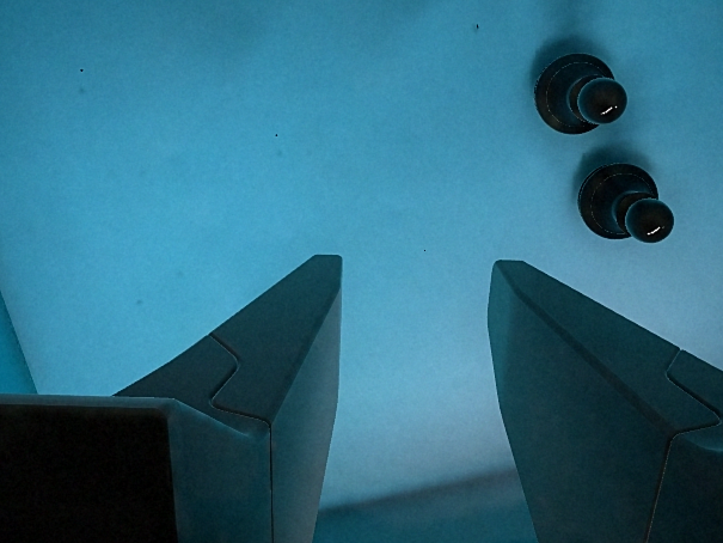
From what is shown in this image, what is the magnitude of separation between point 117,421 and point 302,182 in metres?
0.12

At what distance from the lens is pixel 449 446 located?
0.581ft

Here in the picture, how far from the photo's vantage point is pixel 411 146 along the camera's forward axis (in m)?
0.16

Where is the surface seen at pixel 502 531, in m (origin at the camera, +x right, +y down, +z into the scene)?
(0.033, 0.061, 0.184)

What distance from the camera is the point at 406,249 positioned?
0.16 m

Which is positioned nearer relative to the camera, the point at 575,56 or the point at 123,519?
the point at 123,519

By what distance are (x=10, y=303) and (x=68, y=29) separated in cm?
6.1

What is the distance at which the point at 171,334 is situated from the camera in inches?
6.62

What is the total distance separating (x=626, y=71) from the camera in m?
0.15

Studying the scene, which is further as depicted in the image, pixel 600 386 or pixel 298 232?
pixel 298 232

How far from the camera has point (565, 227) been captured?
0.531 feet

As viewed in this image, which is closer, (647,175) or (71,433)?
(71,433)

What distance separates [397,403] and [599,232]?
0.191 ft

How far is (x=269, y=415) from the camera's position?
0.06 metres

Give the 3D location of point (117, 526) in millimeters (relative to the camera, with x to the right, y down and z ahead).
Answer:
(-12, 13, 39)

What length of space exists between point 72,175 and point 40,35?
2.9cm

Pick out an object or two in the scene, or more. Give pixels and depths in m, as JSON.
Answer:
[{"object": "black chess pawn", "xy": [571, 110], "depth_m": 0.144}]

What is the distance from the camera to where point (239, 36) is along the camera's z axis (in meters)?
0.15
